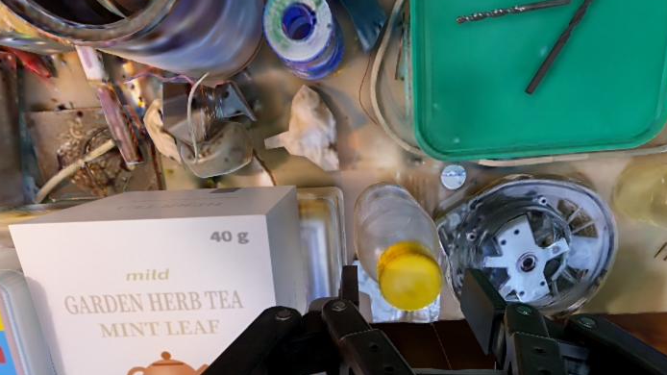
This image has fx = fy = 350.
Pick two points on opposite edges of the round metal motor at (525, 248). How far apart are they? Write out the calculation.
Physical size ≈ 9.0 cm
Opposite edges: (473, 216), (562, 271)
Apparent size = sqrt((562 - 473)^2 + (271 - 216)^2) = 105 px
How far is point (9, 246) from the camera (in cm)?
18.1
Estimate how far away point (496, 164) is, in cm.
30.1
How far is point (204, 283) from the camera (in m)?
0.148
